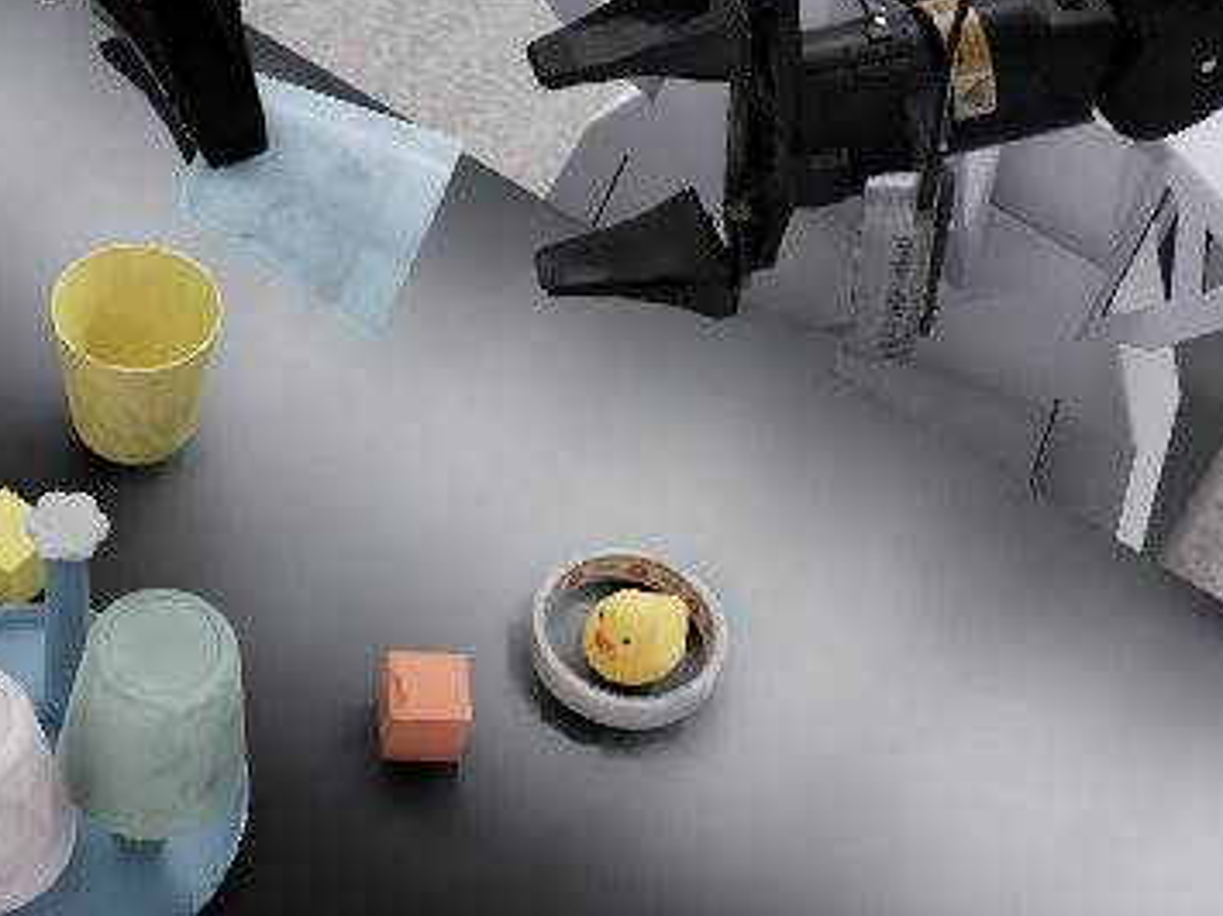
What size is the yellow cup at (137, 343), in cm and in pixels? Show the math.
Actual span ≈ 10.0 cm
Edges: (137, 244), (137, 464)
Span in the image = 464 - 244 = 220 px
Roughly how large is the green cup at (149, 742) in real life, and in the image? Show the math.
Actual span ≈ 10.3 cm
Edges: (149, 588), (149, 840)
Span in the image = 840 - 588 = 252 px
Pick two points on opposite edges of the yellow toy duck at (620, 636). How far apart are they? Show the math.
Actual span ≈ 4.5 cm
Edges: (585, 633), (685, 642)
Span in the image = √((685 - 585)² + (642 - 633)²) = 100 px
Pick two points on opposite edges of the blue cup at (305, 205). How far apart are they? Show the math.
Actual span ≈ 6.5 cm
Edges: (272, 273), (355, 107)
Span in the image = √((355 - 272)² + (273 - 107)²) = 186 px
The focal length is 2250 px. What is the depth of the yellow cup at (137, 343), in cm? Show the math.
Depth = focal length · actual span / span in the image = 2250 · 10.0 / 220 = 102.3 cm
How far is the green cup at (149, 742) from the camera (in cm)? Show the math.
Depth = focal length · actual span / span in the image = 2250 · 10.3 / 252 = 92.0 cm
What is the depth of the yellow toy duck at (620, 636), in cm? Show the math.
Depth = focal length · actual span / span in the image = 2250 · 4.5 / 100 = 101.2 cm
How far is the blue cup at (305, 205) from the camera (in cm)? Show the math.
Depth = focal length · actual span / span in the image = 2250 · 6.5 / 186 = 78.6 cm
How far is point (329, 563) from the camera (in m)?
1.042
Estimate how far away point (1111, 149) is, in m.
1.246
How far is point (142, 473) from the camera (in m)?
1.055
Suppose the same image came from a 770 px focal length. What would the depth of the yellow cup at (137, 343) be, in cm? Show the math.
Depth = focal length · actual span / span in the image = 770 · 10.0 / 220 = 35.0 cm
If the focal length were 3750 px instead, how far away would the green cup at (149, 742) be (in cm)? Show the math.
Depth = focal length · actual span / span in the image = 3750 · 10.3 / 252 = 153.3 cm
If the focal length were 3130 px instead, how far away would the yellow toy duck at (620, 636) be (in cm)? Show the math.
Depth = focal length · actual span / span in the image = 3130 · 4.5 / 100 = 140.8 cm
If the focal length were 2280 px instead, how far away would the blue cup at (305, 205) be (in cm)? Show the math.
Depth = focal length · actual span / span in the image = 2280 · 6.5 / 186 = 79.7 cm
